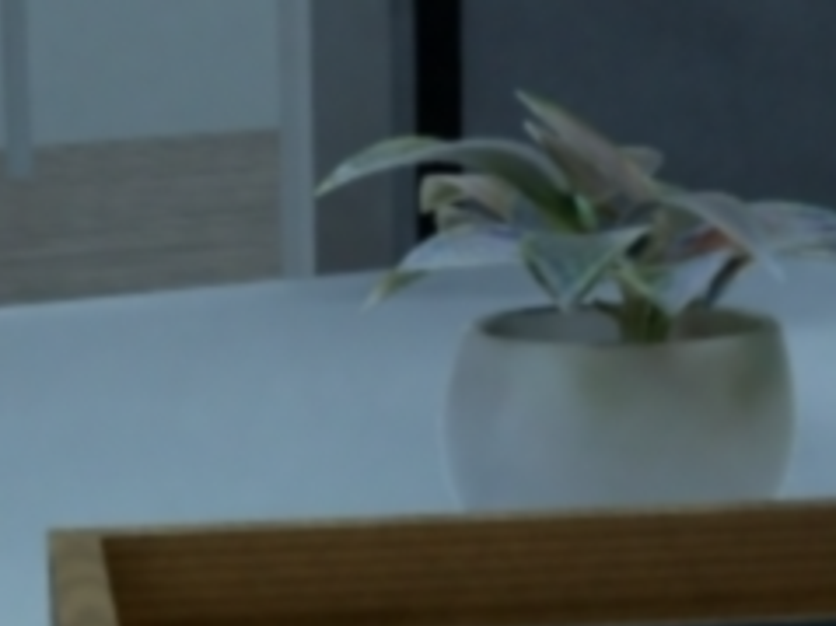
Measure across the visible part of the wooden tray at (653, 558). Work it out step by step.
True span ≈ 1.8 cm
Edge pixels: (652, 504), (656, 618)
Span in the image = √((656 − 652)² + (618 − 504)²) = 114 px
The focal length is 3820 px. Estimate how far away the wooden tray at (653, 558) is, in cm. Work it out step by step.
Distance = focal length × true span ÷ span in the image = 3820 × 1.8 ÷ 114 = 60.3 cm
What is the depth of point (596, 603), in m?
0.605
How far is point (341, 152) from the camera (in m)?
1.321
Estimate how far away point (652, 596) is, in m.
0.605
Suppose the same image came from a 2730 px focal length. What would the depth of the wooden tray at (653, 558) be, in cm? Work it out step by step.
Distance = focal length × true span ÷ span in the image = 2730 × 1.8 ÷ 114 = 43.1 cm
